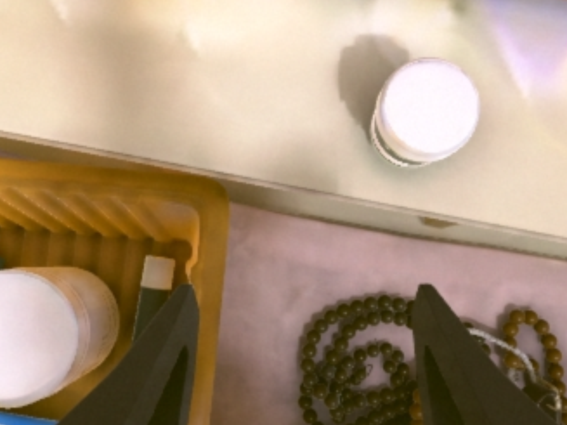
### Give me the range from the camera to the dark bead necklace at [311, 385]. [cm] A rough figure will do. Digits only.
25

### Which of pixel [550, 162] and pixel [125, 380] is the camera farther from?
pixel [550, 162]

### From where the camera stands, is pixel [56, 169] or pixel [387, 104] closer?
pixel [387, 104]

